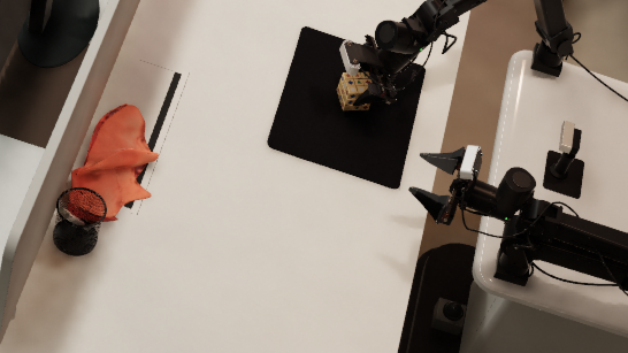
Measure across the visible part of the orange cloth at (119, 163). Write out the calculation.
Actual span ≈ 17.3 cm
Edges: (92, 134), (150, 197)
Span in the image = √((150 - 92)² + (197 - 134)²) = 86 px
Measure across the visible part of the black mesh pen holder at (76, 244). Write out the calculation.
Actual span ≈ 8.2 cm
Edges: (56, 219), (99, 224)
Span in the image = √((99 - 56)² + (224 - 219)²) = 43 px
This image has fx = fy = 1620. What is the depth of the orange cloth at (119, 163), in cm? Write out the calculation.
Distance from the camera = focal length × actual span / span in the image = 1620 × 17.3 / 86 = 325.9 cm
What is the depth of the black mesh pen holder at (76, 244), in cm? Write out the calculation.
Distance from the camera = focal length × actual span / span in the image = 1620 × 8.2 / 43 = 308.9 cm
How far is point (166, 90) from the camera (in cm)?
328.3
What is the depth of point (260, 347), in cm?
299.0
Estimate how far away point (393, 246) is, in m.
3.22
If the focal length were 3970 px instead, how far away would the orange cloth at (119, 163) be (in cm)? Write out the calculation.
Distance from the camera = focal length × actual span / span in the image = 3970 × 17.3 / 86 = 798.6 cm
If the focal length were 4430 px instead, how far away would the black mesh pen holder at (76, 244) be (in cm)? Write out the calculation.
Distance from the camera = focal length × actual span / span in the image = 4430 × 8.2 / 43 = 844.8 cm
